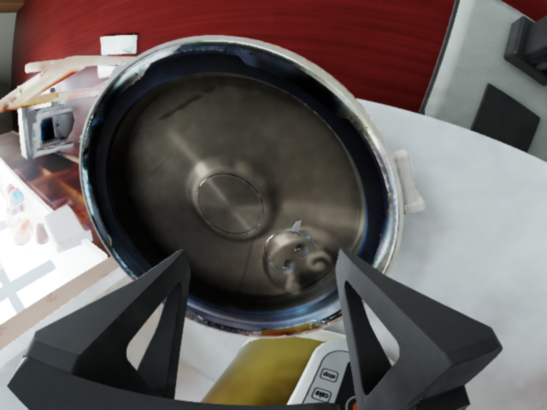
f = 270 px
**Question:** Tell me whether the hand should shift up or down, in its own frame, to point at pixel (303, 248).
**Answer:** The gripper should go down.

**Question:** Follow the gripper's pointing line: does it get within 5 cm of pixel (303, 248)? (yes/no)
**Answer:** no

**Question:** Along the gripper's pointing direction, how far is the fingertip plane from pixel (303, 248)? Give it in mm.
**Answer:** Something like 81 mm.

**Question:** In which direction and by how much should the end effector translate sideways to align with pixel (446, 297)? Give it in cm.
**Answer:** Maybe 18.0 cm right.

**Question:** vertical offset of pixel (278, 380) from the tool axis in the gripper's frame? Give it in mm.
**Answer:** It's 178 mm down in the gripper's frame.

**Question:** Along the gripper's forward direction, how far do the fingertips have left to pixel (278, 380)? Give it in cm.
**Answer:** Still 1.6 cm.

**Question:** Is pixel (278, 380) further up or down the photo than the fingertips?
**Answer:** In the photo, pixel (278, 380) appears further down.

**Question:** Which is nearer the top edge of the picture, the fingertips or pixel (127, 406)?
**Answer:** The fingertips are nearer the top of the picture than pixel (127, 406).

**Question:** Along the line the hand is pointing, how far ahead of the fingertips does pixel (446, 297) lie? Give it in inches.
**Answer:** Approximately 1.9 in.

